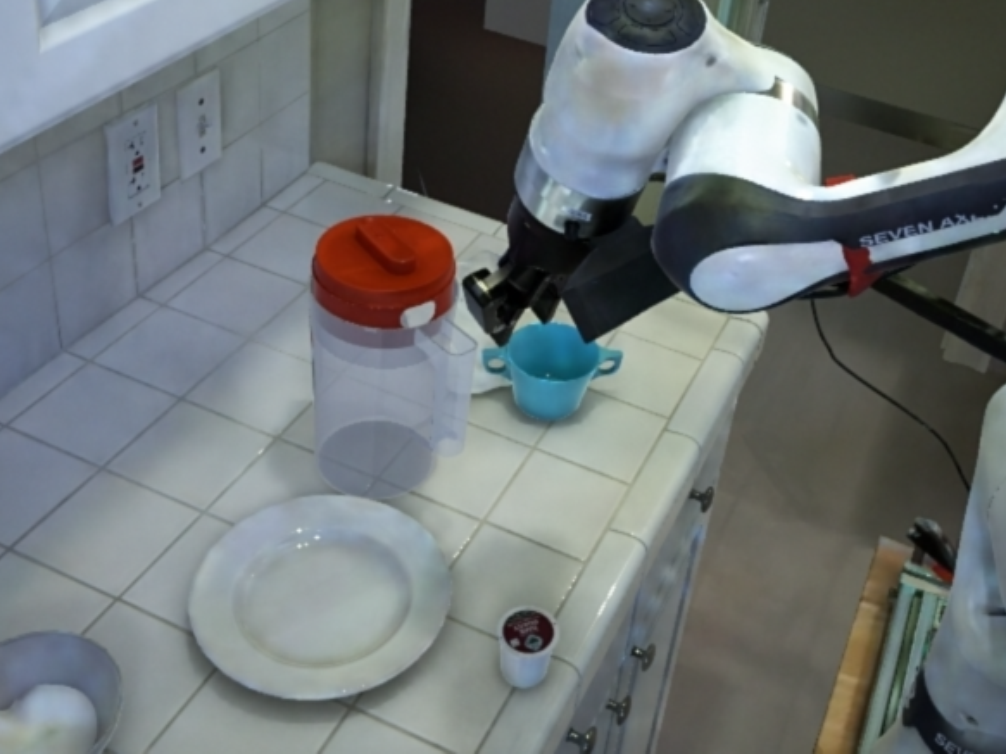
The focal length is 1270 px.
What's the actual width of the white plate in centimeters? 21.0 cm
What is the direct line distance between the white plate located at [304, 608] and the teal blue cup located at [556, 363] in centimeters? 39.1 cm
